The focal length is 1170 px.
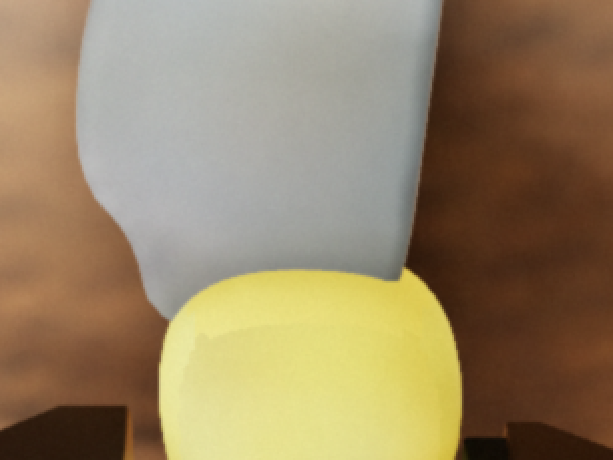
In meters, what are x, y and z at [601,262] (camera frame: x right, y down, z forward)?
(0.023, 0.003, 0.092)

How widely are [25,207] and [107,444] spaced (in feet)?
0.084

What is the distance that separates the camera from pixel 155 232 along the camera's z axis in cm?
6.5

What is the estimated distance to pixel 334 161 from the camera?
0.062 metres

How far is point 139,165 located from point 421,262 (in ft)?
0.115

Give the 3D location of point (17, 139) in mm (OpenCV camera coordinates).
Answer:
(-21, -7, 87)

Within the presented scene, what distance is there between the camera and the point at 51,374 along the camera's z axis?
9.7 centimetres

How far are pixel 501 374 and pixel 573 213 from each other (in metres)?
0.016

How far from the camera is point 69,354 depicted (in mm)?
96

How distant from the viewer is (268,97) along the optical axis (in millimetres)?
60

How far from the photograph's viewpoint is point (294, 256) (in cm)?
6.5

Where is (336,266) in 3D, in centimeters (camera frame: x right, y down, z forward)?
(0.2, 0.2, 6.5)

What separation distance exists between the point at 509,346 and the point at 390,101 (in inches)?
1.63

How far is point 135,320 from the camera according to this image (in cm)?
9.5

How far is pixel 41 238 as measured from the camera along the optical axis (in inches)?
3.57

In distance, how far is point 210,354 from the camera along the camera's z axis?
6.3 cm

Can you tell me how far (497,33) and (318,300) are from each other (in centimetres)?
2.9
